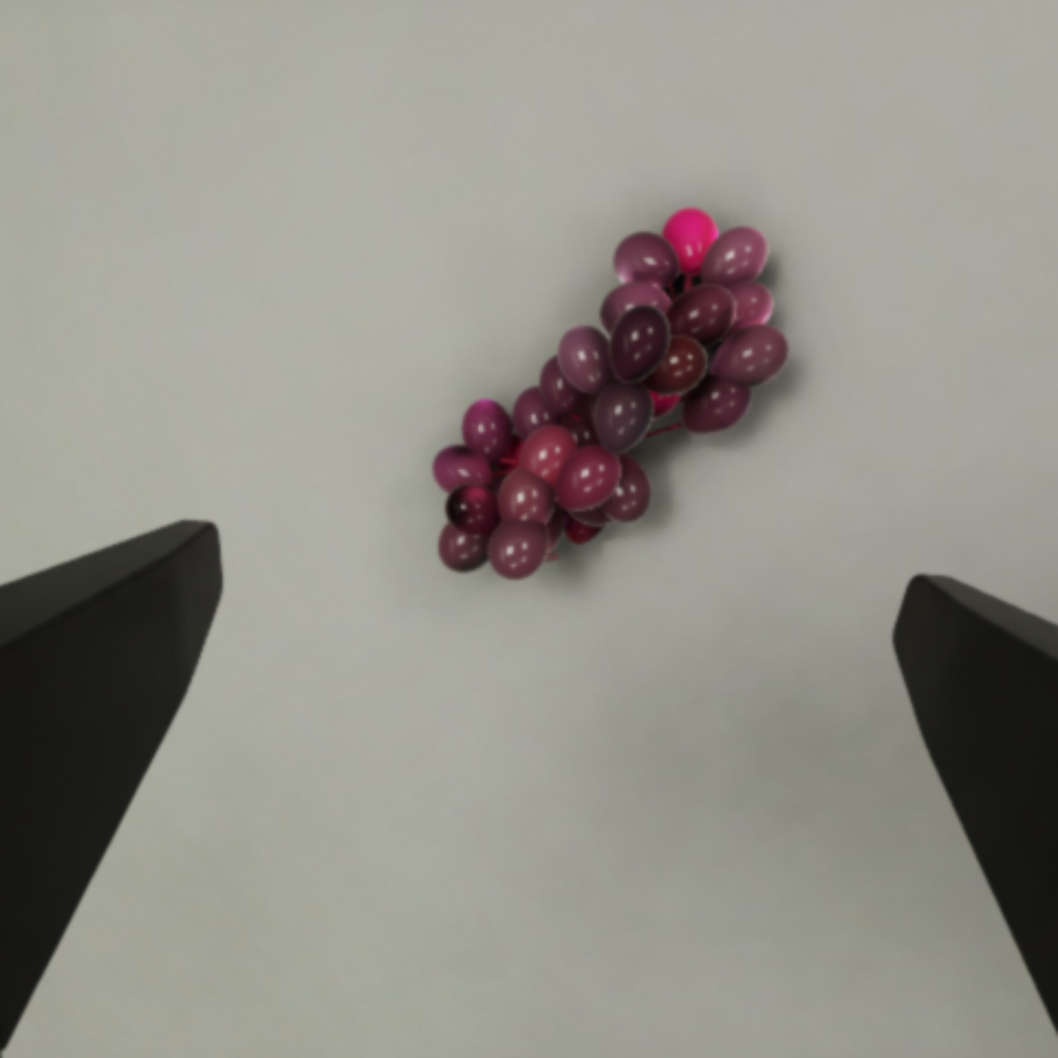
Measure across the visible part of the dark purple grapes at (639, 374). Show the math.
Actual size ~ 13.6 cm
Endpoints: (458, 573), (764, 239)
Apparent size = sqrt((764 - 458)**2 + (573 - 239)**2) = 453 px
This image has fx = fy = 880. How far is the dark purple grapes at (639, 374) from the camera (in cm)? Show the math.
Depth = focal length * actual size / apparent size = 880 * 13.6 / 453 = 26.4 cm
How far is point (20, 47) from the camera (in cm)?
36.1
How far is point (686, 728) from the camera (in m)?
0.29
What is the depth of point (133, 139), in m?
0.35
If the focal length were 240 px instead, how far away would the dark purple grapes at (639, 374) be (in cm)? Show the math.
Depth = focal length * actual size / apparent size = 240 * 13.6 / 453 = 7.2 cm
